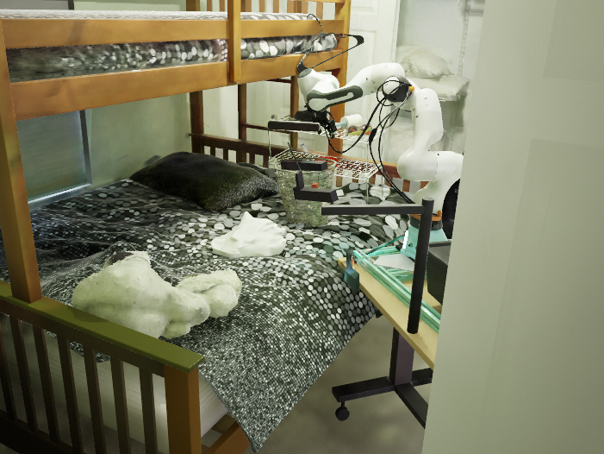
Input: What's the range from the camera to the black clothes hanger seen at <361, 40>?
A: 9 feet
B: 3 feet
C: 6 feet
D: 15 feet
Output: A
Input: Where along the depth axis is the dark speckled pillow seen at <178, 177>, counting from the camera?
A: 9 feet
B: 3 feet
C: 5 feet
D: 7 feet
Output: A
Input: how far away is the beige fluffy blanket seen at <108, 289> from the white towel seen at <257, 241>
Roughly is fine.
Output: 3 feet
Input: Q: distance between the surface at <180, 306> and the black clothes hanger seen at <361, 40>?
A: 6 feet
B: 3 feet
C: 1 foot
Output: A
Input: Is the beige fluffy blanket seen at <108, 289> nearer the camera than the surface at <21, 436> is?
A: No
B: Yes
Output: B
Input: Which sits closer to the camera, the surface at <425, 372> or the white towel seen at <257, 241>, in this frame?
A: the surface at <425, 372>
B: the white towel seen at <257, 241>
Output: B
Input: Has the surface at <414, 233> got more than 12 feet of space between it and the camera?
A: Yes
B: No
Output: B
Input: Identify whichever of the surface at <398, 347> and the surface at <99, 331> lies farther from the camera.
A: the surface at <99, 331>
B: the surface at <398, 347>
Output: B
